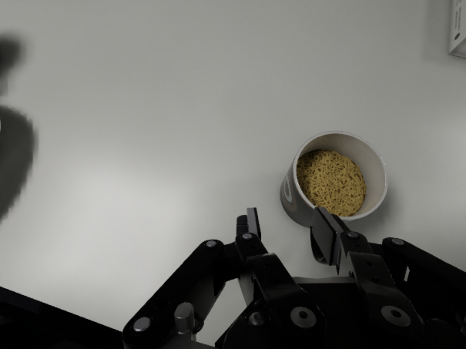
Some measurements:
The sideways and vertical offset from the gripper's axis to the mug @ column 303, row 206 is 2.9 cm right and 1.5 cm down.
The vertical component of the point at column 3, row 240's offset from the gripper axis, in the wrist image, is 8.4 cm down.
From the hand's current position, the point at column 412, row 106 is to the right.
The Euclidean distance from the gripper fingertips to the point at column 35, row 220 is 32.4 cm.
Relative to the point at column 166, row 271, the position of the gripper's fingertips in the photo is higher.
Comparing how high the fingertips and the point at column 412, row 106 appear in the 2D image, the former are lower.
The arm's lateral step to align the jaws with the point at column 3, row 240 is 33.0 cm left.
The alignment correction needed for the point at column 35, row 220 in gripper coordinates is 29.5 cm left and 6.3 cm down.
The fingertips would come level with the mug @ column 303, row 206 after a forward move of 5.9 cm.
